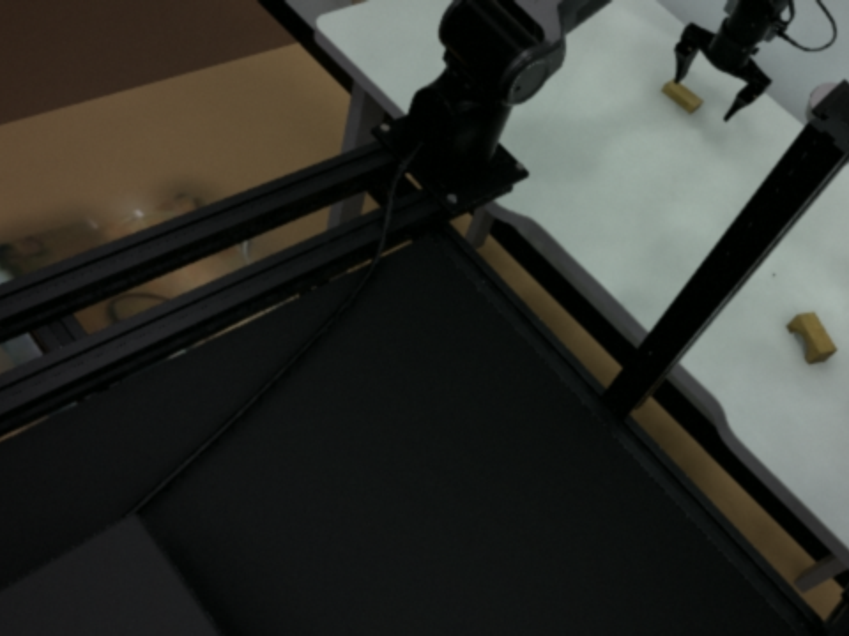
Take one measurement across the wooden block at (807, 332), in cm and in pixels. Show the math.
Actual size ≈ 6.9 cm
Edges: (797, 314), (825, 361)
Apparent size = sqrt((825 - 797)^2 + (361 - 314)^2) = 55 px
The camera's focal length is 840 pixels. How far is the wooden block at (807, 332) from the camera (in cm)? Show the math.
Distance = focal length * actual size / apparent size = 840 * 6.9 / 55 = 105.4 cm
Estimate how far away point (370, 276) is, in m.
0.756
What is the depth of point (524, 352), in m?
0.767
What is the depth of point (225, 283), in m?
0.686
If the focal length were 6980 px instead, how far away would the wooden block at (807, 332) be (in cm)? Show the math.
Distance = focal length * actual size / apparent size = 6980 * 6.9 / 55 = 875.7 cm
